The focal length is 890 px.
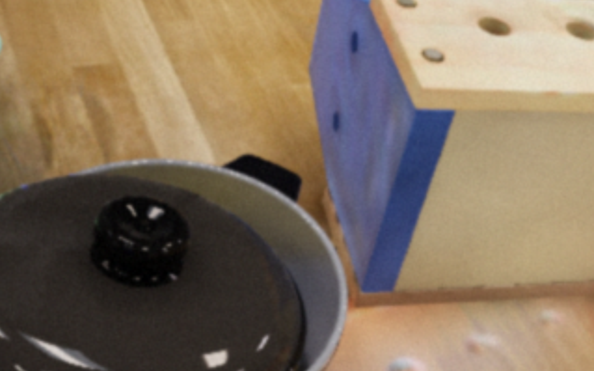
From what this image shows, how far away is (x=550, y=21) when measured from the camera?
36.7 centimetres

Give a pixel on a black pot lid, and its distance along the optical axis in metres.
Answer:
(108, 280), 0.276 metres

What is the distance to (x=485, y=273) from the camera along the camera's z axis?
1.296ft

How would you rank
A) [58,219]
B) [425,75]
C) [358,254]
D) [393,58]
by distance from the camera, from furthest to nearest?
[358,254] → [393,58] → [425,75] → [58,219]

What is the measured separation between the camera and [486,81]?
0.324 meters

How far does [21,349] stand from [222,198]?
0.128 meters

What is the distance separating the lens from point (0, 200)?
300 mm

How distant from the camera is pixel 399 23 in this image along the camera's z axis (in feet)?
1.131

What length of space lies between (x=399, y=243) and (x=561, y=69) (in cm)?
9.6

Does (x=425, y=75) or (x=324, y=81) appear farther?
(x=324, y=81)

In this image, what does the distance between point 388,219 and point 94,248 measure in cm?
12.3

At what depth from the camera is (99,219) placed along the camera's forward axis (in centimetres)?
27.7

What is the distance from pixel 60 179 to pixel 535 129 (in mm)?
177

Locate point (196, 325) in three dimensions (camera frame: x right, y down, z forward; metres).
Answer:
(-0.030, 0.043, 0.272)

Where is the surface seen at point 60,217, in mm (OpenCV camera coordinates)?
(-77, 11, 296)

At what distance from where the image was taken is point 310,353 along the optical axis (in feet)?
1.159

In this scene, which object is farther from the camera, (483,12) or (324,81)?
(324,81)

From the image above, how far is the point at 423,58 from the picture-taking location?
32.8 cm
